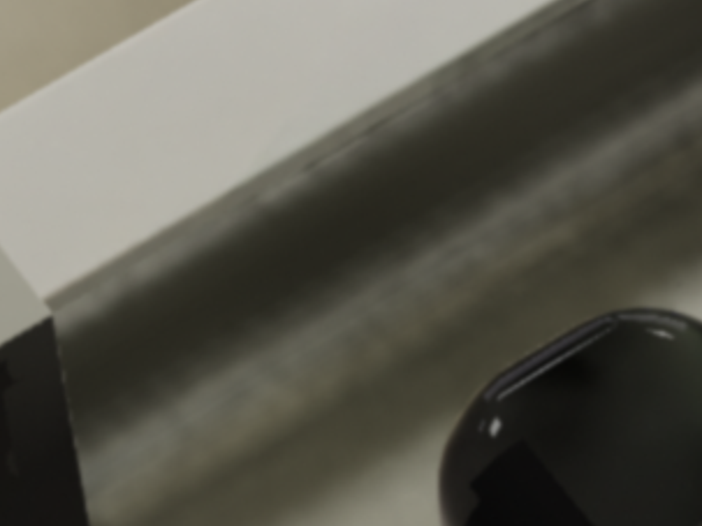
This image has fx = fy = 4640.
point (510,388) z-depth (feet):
4.7
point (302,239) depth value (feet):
7.2
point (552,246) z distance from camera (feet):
7.5
